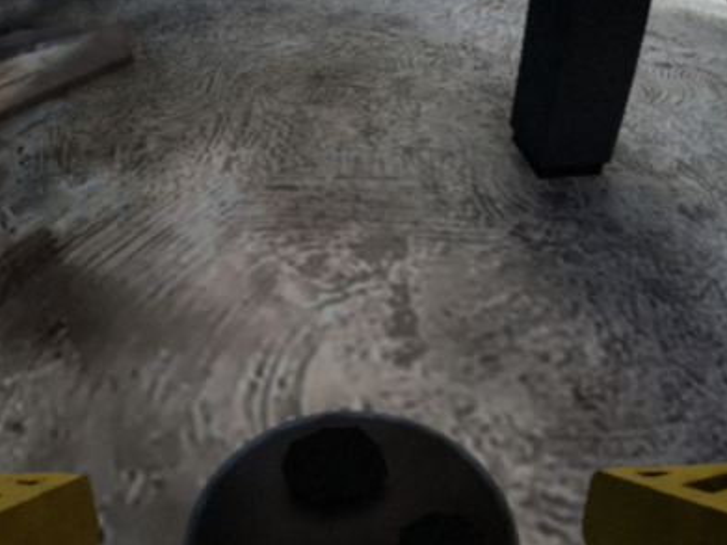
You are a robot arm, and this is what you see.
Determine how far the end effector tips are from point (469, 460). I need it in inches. 1.0 in.
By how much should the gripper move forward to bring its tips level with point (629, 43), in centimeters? 14.9 cm.
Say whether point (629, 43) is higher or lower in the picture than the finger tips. Higher.
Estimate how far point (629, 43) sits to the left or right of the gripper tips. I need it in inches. 5.3 in right.
